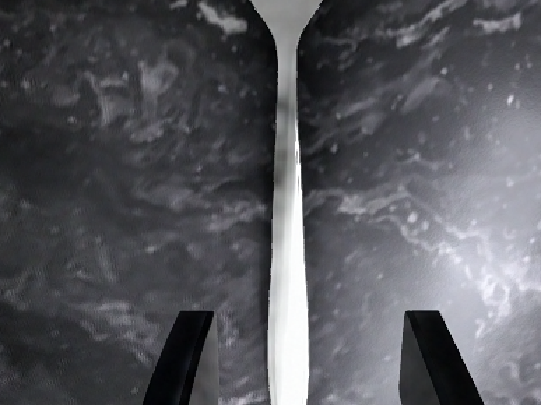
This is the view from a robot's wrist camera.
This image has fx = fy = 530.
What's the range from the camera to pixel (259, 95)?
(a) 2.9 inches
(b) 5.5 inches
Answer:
b
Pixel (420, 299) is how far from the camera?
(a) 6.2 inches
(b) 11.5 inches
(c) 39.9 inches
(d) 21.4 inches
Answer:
a
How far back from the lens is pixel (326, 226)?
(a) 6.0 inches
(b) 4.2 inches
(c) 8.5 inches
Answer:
a
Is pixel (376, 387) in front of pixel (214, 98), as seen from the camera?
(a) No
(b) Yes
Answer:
a
